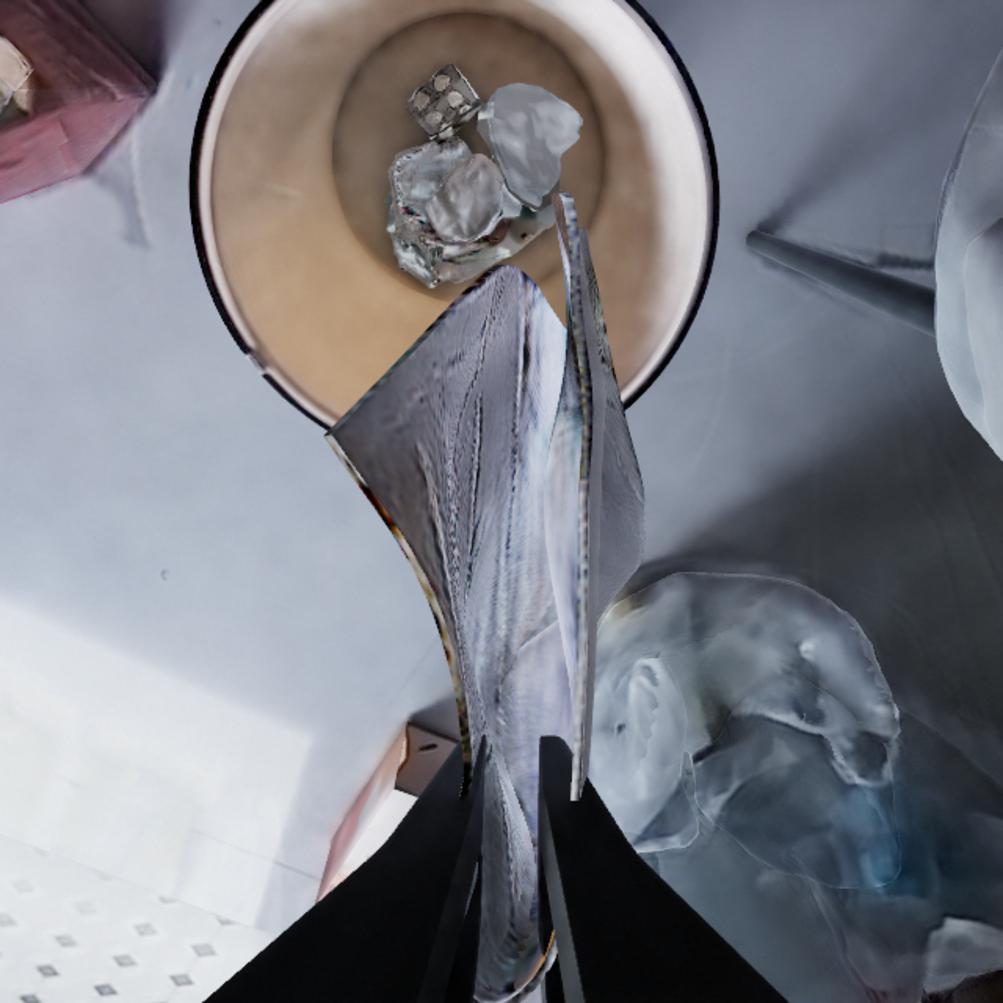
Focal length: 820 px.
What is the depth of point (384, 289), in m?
0.613
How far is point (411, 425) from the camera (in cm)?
8.3
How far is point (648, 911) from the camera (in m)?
0.066
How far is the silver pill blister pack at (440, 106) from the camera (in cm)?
53.0
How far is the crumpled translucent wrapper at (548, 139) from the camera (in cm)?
60.1
